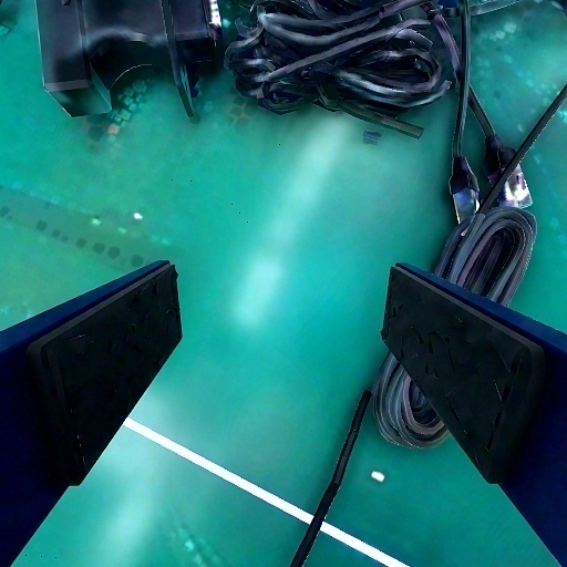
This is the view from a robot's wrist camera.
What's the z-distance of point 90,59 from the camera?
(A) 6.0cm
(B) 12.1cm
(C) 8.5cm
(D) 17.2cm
B

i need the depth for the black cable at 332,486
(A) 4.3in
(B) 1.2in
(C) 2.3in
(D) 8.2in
A

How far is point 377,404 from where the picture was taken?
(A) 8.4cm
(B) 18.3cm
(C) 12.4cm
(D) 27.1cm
C

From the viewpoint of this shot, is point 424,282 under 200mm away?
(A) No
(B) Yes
B

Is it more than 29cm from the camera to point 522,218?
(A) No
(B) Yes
A

